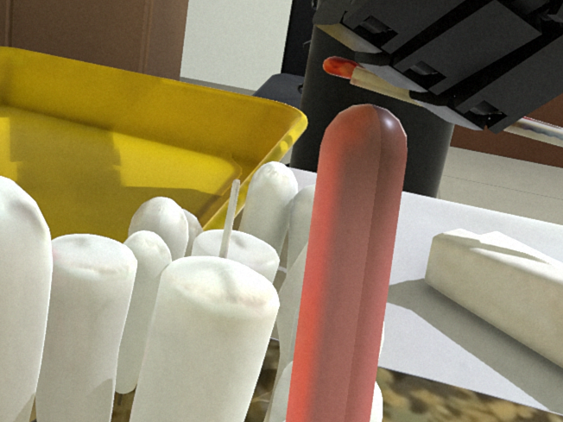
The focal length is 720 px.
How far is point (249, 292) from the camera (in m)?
0.095
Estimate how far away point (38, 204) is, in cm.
42.2
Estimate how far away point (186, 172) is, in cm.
50.2
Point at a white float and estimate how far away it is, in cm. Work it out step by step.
Pixel: (183, 420)
Opposite edges: (142, 360), (255, 385)
Size in the image = sqrt((255 - 142)^2 + (385 - 360)^2) = 116 px
Physical size ≈ 1.6 cm
Depth = focal length * physical size / size in the image = 720 * 1.6 / 116 = 9.9 cm
